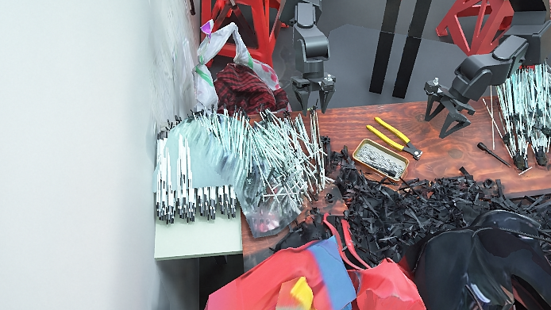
How far away does the red bag located at (396, 295) sit from the point where this was shot in meters? Format: JSON -> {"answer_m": 1.09}
distance from camera to pixel (397, 226) in meters? Format: JSON -> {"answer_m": 1.28}
Pixel (510, 196) is how far from the camera in meters? Format: JSON -> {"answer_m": 1.34}
Depth estimate for pixel (506, 63), please. Answer in meters. Format: JSON -> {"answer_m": 1.26}
Which has the larger depth value, pixel (412, 239) or pixel (279, 25)? Format: JSON -> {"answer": "pixel (279, 25)"}
